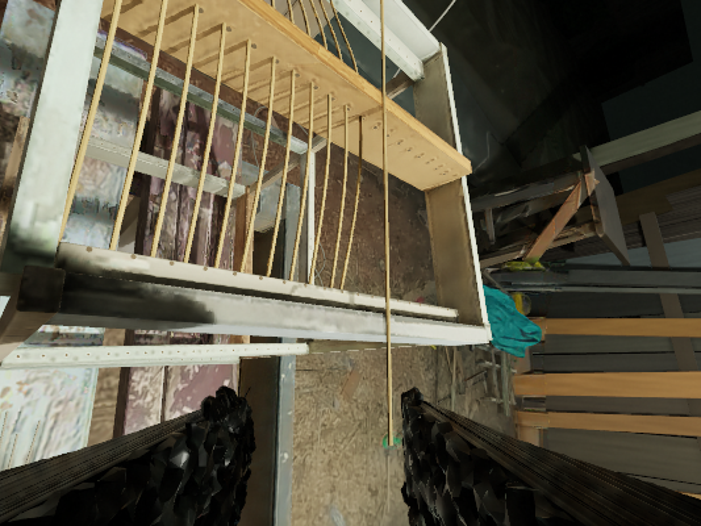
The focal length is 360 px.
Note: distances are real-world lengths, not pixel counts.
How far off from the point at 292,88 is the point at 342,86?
2.4cm

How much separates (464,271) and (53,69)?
0.209 meters

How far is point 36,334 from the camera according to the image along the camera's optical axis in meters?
0.335

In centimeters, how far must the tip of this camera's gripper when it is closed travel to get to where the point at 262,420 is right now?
55.0

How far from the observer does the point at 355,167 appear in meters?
1.716

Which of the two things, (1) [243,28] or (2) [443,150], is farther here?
(2) [443,150]

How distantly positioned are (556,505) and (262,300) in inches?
3.67

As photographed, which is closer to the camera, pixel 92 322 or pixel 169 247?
pixel 92 322

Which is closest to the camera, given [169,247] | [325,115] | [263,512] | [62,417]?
[325,115]

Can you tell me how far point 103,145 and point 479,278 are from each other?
0.367 metres

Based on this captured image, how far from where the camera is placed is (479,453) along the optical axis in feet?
0.122

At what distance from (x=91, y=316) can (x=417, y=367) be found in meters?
1.708

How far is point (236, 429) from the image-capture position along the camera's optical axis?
65 millimetres

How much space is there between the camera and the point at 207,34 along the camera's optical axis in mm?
126

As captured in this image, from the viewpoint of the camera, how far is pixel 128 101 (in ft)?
1.459

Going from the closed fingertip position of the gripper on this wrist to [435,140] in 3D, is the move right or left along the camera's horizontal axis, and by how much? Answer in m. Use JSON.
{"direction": "right", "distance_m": 0.054}

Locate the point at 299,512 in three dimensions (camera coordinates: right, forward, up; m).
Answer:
(-0.158, 1.101, -0.769)

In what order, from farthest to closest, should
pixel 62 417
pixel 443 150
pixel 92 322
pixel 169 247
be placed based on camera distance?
pixel 169 247, pixel 62 417, pixel 443 150, pixel 92 322

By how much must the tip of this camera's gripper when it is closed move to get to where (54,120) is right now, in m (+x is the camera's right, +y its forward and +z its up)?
(-0.060, 0.003, 0.065)

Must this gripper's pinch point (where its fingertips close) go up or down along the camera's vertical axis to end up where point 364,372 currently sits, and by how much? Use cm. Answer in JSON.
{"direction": "down", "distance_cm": 40.2}

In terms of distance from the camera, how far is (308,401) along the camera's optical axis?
3.975ft

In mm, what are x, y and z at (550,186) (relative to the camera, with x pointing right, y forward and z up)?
(909, 1649, 350)

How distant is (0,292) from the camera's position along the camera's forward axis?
0.080m

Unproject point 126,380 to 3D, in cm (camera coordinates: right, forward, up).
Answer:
(-24.7, 39.0, -13.0)

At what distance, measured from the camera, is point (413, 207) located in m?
1.990

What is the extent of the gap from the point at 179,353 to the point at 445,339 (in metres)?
0.174

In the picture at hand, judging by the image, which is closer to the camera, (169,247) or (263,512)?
(169,247)
